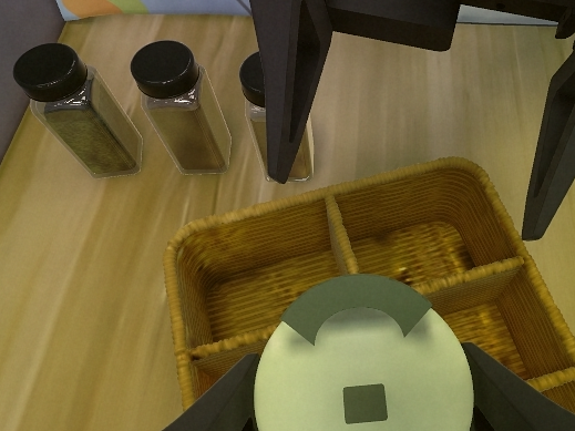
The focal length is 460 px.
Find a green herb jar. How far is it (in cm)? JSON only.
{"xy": [106, 154], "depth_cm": 36.6}
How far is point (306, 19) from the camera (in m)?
0.166
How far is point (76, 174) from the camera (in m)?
0.396
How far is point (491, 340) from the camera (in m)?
0.327
